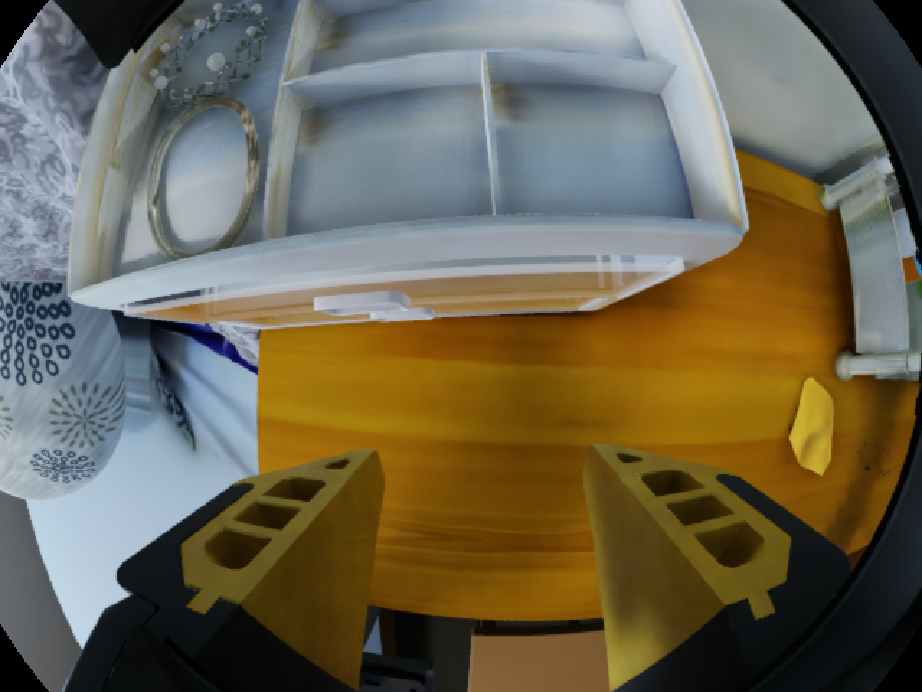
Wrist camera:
Prompt: Where's the pearl bead bracelet near (219, 61) relative to the claw, left or right?
(A) left
(B) right
Response: (A)

Prompt: Where's the yellow cloth near (808, 451) relative to the claw, left or right?
(A) left
(B) right
Response: (B)

Prompt: Where's the gold ring bangle near (169, 251) relative to the claw, left or right?
(A) left
(B) right
Response: (A)

Prompt: Where's pixel (618, 221) relative to the claw, left or right?
(A) right
(B) left
Response: (A)

Prompt: Where's pixel (561, 229) relative to the claw, left or right?
(A) left
(B) right
Response: (B)

Prompt: pixel (490, 51) less than 20 cm from the end effector fingertips
(A) Yes
(B) No
Response: (A)

